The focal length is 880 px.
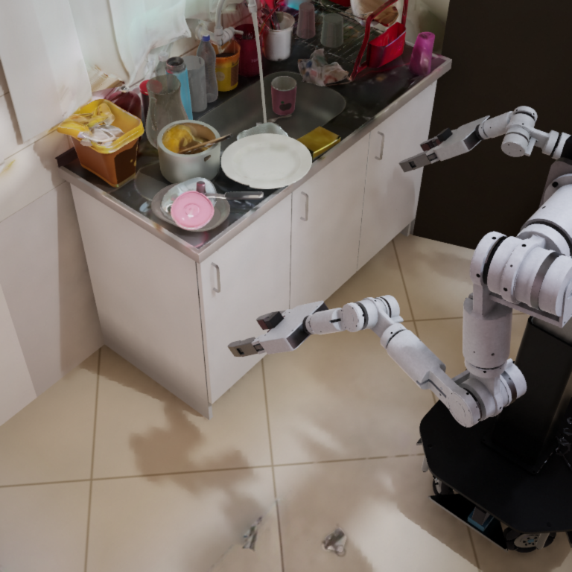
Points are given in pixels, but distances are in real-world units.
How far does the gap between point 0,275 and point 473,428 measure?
4.707ft

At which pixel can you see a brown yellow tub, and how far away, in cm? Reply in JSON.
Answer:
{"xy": [95, 143], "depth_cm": 229.9}

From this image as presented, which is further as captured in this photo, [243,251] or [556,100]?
[556,100]

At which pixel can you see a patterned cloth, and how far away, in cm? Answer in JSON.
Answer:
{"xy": [317, 62], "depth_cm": 281.2}

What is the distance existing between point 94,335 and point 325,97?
1.123m

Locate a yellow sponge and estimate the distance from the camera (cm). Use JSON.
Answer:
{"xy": [319, 137], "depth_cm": 255.1}

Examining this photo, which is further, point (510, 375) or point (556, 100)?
point (556, 100)

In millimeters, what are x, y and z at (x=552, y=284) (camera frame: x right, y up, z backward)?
(454, 2, -1496)

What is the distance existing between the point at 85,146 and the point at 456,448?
1.334m

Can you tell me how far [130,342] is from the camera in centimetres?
293.7

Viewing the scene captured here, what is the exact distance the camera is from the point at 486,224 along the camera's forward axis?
10.963 ft

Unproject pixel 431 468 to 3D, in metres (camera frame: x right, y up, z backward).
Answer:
(0.407, -0.511, -2.452)

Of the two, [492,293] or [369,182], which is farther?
[369,182]

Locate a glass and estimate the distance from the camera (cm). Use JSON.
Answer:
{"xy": [334, 29], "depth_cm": 283.0}

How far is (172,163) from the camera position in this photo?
7.792ft

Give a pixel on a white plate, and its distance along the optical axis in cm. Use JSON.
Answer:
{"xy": [247, 156], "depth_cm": 248.7}

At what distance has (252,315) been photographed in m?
2.725

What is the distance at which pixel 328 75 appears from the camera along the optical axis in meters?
2.776

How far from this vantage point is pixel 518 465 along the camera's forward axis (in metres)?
2.450

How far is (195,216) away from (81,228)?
0.556 m

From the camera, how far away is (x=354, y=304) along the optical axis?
196.5 cm

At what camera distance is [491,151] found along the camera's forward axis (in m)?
3.108
